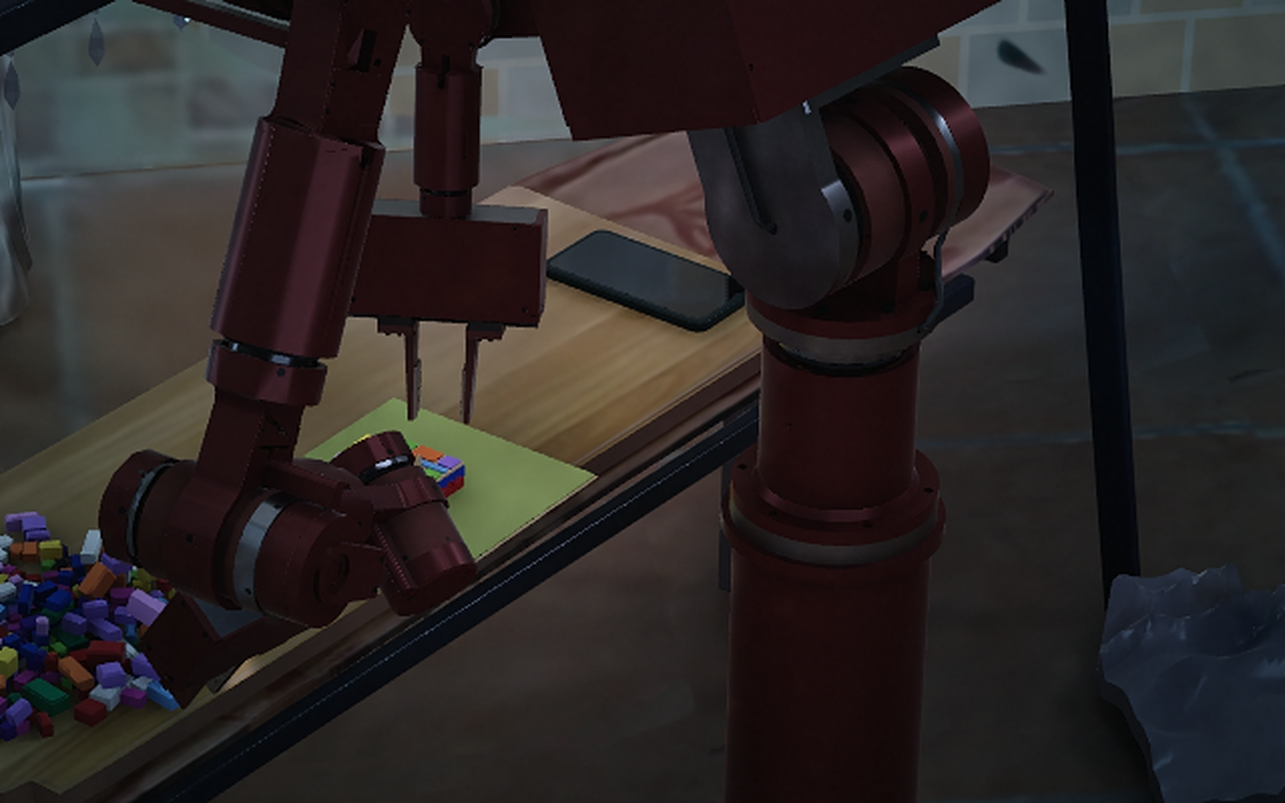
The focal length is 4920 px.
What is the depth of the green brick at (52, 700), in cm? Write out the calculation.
Physical size: about 3.4 cm
Edge pixels: (26, 685), (67, 710)
Apparent size = sqrt((67 - 26)^2 + (710 - 685)^2) = 48 px
Depth = focal length * physical size / apparent size = 4920 * 3.4 / 48 = 348.5 cm
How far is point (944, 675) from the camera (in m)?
4.325
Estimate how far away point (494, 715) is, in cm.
425.5
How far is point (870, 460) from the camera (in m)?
3.118
